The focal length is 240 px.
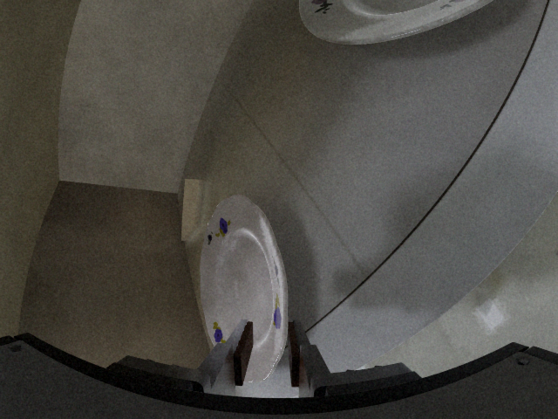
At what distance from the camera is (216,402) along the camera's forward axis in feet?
0.11

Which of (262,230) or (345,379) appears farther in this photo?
(262,230)

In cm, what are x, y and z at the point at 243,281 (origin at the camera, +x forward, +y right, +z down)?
(27.0, -4.1, 8.3)

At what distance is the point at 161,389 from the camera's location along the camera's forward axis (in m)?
0.04

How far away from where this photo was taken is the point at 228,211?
26.8 cm

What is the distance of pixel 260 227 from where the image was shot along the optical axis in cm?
21.0

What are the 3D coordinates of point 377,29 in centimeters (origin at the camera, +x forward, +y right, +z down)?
(10.7, 5.8, -10.6)

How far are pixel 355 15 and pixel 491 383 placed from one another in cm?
20.2

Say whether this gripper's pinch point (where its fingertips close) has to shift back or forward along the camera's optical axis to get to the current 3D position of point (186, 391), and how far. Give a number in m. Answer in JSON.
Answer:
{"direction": "back", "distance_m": 0.090}

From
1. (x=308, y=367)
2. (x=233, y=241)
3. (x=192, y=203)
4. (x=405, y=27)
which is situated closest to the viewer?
(x=308, y=367)

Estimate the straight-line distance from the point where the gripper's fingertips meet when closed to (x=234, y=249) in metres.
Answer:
0.17

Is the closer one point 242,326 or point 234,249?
point 242,326

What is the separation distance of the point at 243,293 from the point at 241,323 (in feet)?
0.50

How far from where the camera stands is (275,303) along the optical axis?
7.45 inches

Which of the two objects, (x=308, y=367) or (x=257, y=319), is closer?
(x=308, y=367)

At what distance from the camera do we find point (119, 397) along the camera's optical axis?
0.093ft

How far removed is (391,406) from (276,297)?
0.529 feet

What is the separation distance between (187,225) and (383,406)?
0.50m

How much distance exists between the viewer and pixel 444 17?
0.221ft

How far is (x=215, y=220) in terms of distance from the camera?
29.4 cm

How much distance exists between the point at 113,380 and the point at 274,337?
0.17 meters

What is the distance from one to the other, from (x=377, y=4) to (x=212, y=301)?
1.223 ft

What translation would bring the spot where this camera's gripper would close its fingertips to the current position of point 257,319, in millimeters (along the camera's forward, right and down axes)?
(114, -18, 46)

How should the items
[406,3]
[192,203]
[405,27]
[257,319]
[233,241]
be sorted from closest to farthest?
[405,27] → [406,3] → [257,319] → [233,241] → [192,203]

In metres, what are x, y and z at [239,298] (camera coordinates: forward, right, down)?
(0.277, -0.048, 0.108)

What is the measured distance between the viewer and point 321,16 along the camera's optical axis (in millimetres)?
148

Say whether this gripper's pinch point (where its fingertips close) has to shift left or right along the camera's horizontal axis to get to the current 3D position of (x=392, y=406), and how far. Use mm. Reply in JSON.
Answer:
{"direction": "right", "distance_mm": 25}
